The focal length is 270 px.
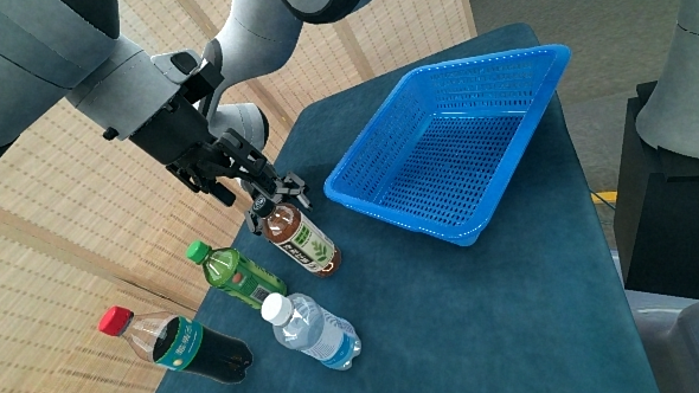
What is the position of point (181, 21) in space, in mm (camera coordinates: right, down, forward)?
(-724, -744, 1001)

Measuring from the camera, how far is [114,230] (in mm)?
878

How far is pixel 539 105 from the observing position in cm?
37.2

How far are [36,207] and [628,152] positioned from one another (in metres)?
1.428

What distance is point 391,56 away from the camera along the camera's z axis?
1266 millimetres

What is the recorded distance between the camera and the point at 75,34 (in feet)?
0.447

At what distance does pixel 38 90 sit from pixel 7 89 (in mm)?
15

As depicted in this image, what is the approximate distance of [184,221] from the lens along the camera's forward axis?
107.7 cm

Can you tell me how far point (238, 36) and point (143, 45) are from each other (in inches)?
35.58

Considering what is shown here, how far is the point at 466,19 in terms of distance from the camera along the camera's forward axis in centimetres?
128.9

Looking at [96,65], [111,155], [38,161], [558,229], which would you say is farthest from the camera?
[111,155]

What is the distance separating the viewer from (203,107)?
445 millimetres

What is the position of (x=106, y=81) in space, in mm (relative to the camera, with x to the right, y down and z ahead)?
(-219, -103, 203)

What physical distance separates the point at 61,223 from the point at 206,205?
0.489 m

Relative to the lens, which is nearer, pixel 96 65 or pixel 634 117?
pixel 96 65

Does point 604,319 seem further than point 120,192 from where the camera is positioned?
No

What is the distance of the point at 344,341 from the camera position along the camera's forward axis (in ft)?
1.189
